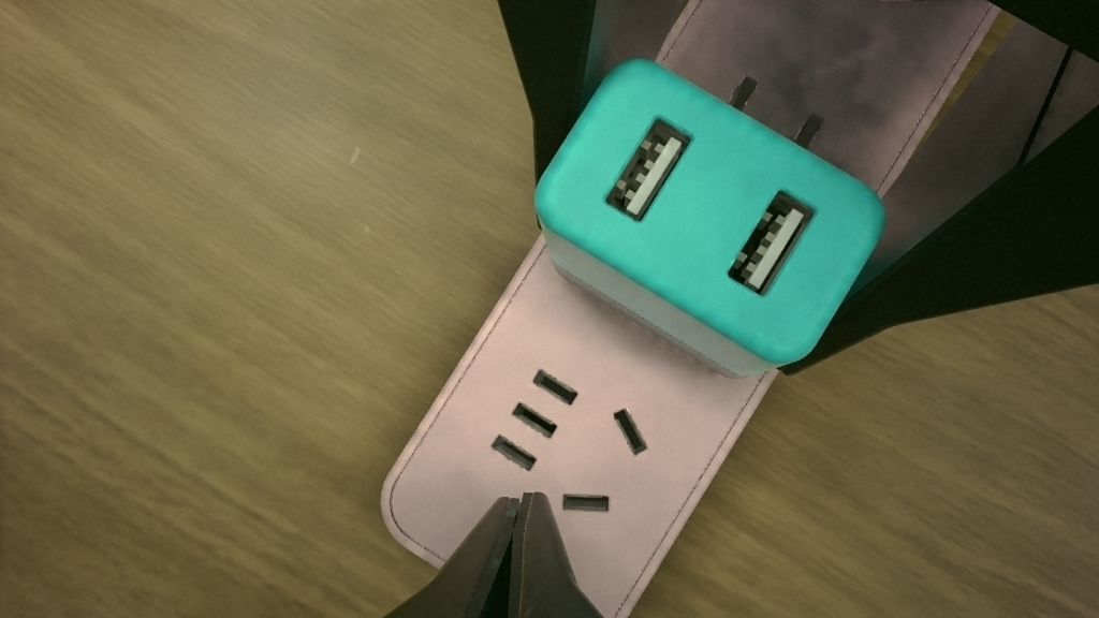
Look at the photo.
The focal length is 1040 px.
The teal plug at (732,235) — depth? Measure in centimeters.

12.7 centimeters or so.

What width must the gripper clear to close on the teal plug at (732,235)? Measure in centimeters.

The teal plug at (732,235): about 3.9 centimeters.

